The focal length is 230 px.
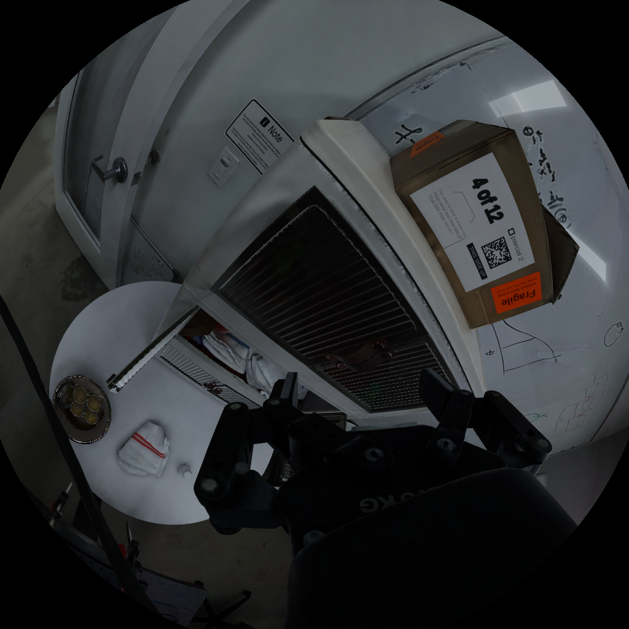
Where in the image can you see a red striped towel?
(155, 453)

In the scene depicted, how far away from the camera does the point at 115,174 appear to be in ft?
1.47

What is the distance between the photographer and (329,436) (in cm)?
7.5

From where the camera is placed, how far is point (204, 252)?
250 millimetres

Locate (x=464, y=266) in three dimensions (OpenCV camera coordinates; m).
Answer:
(0.187, -0.060, 0.246)

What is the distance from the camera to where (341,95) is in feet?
1.16

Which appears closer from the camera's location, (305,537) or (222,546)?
(305,537)

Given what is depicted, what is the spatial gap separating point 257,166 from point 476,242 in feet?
1.85

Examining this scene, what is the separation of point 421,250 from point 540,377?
975 mm

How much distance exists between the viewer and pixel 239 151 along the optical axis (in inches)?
20.12

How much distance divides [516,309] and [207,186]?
839mm

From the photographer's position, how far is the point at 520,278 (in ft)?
0.72

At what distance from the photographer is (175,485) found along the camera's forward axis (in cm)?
53.8

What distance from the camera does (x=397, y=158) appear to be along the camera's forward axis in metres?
0.30

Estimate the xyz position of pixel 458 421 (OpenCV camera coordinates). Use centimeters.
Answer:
(5.9, 4.4, 7.6)

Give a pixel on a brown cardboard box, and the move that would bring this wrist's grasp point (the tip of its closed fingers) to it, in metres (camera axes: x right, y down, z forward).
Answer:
[506,255], offset (0.202, -0.117, 0.046)

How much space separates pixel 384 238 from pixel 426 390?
121mm

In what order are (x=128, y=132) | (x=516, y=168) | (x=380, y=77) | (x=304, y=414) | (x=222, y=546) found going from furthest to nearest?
(x=222, y=546), (x=128, y=132), (x=380, y=77), (x=516, y=168), (x=304, y=414)

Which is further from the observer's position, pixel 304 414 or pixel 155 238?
pixel 155 238

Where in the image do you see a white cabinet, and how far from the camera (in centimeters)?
[335, 278], 23.1 centimeters
